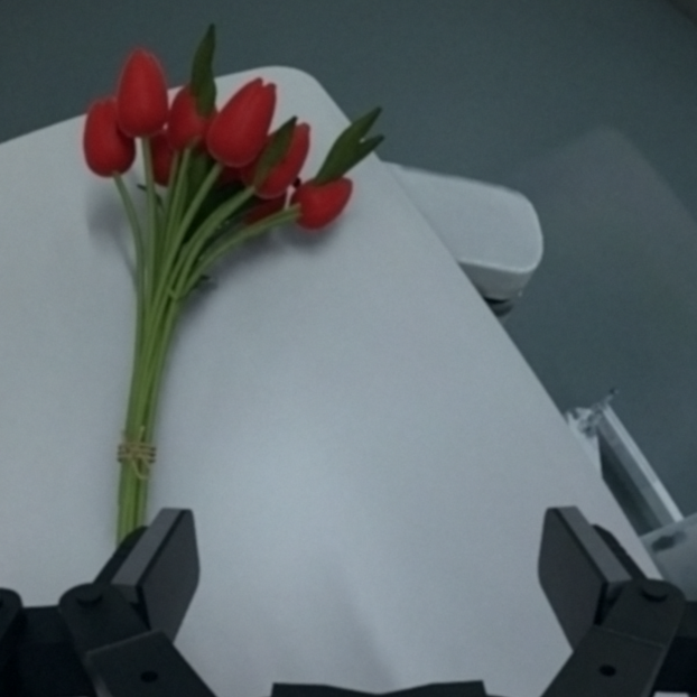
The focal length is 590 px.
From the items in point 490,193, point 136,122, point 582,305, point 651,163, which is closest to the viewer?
point 136,122

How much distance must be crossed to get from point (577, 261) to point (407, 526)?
1295 millimetres

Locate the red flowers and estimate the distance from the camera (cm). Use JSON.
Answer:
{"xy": [194, 145], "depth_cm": 32.1}

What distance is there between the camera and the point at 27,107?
1504 mm

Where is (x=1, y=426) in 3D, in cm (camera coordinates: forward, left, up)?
(30.9, 20.8, -4.6)

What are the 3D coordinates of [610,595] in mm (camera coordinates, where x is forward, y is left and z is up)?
(97, -50, -47)

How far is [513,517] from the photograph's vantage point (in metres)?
0.322

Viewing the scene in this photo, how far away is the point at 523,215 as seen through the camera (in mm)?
495

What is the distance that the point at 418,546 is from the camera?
1.010 ft

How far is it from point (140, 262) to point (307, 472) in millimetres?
153

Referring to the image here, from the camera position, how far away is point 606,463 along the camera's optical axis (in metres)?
1.167

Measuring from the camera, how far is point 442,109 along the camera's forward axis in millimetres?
1671

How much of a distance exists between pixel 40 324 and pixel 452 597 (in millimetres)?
300

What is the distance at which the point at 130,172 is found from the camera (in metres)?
0.415

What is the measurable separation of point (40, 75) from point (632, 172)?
6.329ft

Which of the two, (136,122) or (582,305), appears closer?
(136,122)

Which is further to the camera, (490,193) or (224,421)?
(490,193)

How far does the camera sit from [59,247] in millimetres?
375
